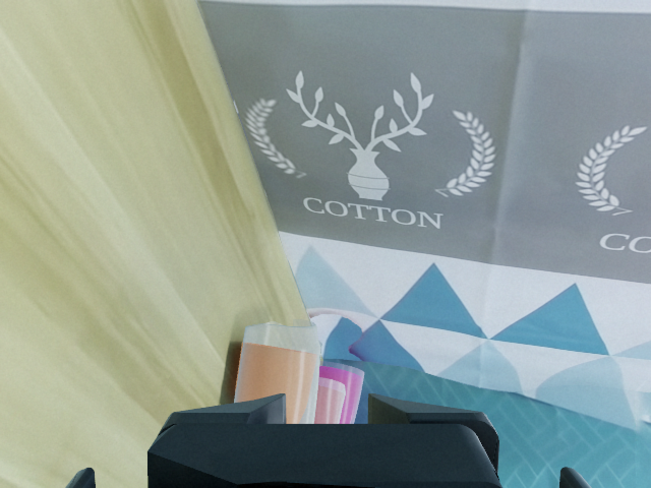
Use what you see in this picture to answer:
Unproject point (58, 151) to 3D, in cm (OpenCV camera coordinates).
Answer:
(-15.5, -5.3, 32.1)

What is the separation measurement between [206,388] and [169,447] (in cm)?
44.0

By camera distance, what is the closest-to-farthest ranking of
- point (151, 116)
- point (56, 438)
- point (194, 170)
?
point (56, 438), point (151, 116), point (194, 170)

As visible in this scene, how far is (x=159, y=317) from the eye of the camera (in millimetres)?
442

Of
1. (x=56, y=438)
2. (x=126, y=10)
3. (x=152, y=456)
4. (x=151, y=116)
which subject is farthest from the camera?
(x=151, y=116)

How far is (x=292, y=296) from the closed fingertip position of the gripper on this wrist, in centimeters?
56.4

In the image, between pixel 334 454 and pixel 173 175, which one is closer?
pixel 334 454

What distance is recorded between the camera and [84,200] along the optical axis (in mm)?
346

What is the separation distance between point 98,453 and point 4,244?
17.2 cm

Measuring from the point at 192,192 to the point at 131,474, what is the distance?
0.751 ft

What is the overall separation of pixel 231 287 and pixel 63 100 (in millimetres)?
283

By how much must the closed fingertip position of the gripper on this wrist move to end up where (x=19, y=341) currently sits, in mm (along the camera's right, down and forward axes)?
(-170, -7, 106)

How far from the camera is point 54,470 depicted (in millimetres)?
343

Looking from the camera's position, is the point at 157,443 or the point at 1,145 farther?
the point at 1,145

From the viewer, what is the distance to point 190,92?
0.456 metres

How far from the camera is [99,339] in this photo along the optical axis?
0.372 metres

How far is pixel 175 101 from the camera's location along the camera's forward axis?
1.428 feet

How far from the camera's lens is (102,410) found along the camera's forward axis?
0.383 metres

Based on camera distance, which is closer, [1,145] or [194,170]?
[1,145]

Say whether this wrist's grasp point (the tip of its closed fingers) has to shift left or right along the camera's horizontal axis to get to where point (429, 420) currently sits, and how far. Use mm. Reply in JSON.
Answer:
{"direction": "right", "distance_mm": 23}

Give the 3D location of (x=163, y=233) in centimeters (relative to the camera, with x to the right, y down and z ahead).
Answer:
(-12.8, -0.8, 43.6)

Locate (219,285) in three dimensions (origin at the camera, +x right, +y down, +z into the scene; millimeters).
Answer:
(-104, 40, 540)

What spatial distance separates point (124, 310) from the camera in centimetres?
39.7

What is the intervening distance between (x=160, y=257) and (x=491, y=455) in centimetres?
35.5

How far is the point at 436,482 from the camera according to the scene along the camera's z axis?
100mm

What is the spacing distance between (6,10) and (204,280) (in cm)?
28.1

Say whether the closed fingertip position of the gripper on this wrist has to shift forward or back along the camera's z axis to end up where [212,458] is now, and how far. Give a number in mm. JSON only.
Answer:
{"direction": "back", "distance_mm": 87}
